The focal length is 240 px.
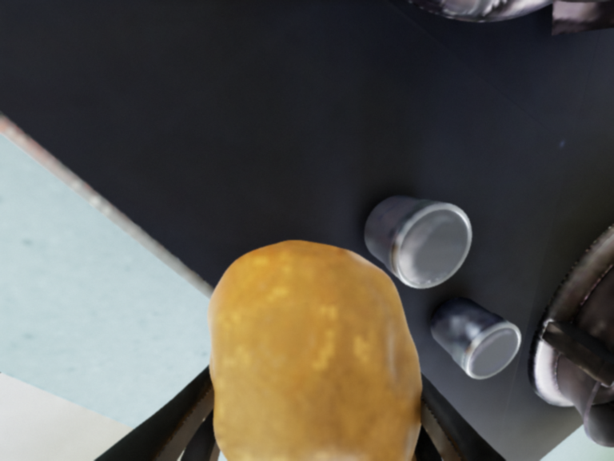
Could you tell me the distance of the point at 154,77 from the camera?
0.292 feet

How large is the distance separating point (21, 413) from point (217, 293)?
1559 mm

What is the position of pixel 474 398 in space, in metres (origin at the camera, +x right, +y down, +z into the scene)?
(0.151, 0.151, 0.215)

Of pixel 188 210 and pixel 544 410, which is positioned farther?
pixel 544 410

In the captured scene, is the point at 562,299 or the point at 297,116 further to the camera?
the point at 562,299

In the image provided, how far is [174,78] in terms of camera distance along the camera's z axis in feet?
0.297

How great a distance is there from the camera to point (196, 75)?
9.2 cm

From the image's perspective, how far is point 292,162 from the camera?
0.365 feet

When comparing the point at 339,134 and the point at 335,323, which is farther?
the point at 339,134

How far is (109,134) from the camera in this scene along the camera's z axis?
0.091 metres

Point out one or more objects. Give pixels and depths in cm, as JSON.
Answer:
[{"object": "stove knob", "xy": [466, 331], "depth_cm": 13.7}]

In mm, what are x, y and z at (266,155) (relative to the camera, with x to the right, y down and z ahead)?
(-18, -34, 107)

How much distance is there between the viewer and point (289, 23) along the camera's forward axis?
0.310ft

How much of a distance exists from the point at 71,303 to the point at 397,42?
0.196 metres

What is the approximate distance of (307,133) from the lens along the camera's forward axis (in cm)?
10.9

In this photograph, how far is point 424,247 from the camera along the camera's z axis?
0.102m

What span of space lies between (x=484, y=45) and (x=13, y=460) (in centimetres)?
187.6

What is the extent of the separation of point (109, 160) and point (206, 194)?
3.7 cm
